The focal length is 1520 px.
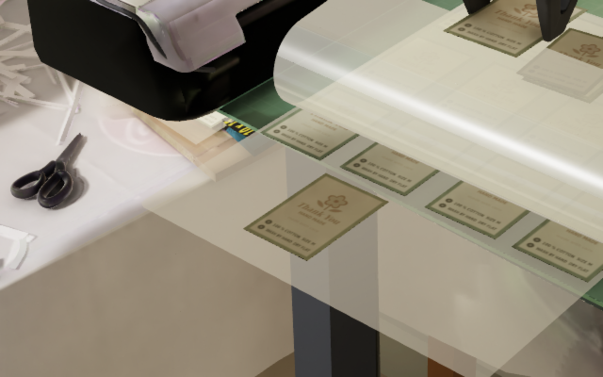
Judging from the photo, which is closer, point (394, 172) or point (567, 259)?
point (567, 259)

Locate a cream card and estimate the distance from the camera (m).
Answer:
(321,215), 0.765 m

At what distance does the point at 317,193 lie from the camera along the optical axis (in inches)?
30.74

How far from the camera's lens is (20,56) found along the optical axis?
1.467 m

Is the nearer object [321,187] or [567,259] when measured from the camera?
[567,259]

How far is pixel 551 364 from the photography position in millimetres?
1515

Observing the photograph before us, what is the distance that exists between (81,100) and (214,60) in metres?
0.574

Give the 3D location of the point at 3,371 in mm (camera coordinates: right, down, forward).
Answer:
(-235, 145, 1199)

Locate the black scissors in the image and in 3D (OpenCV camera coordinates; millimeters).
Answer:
[48, 169], at (-214, -16, 1282)

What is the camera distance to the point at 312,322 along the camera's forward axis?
1272 mm

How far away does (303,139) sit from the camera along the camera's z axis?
0.829m

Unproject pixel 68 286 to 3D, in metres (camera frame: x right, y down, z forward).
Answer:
(-0.186, 0.078, 1.213)

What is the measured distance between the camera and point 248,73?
0.859 m

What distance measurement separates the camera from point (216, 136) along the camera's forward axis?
1319 millimetres

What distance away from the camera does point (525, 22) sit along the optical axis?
2.510 feet

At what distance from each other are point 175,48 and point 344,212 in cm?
13.6

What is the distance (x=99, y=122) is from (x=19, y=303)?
234mm

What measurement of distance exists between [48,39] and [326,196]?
8.65 inches

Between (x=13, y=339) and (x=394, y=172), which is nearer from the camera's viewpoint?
(x=394, y=172)
